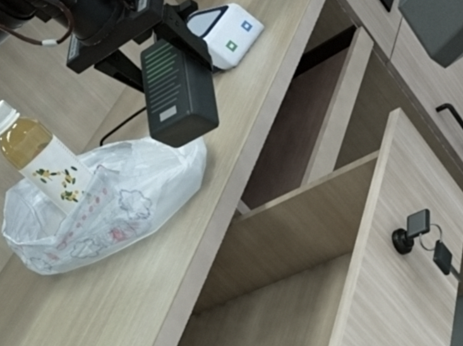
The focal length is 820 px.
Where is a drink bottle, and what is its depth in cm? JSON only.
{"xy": [60, 171], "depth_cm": 100.5}
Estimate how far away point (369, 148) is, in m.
1.469
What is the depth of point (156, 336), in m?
0.720
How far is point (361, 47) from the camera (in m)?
1.273
